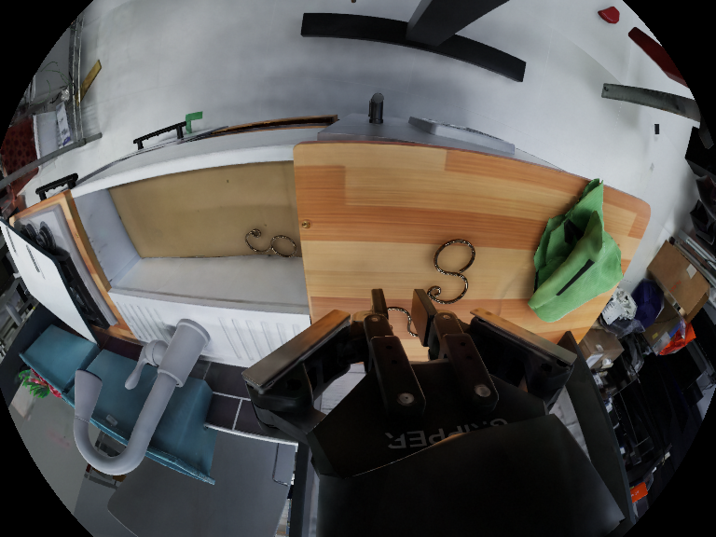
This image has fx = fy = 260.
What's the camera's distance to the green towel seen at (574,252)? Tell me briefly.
The camera is 16.2 cm from the green towel seen at (574,252).
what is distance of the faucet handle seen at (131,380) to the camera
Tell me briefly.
I'd estimate 20.3 cm.
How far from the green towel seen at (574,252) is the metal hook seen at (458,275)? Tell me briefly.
Best guess: 10.8 cm.
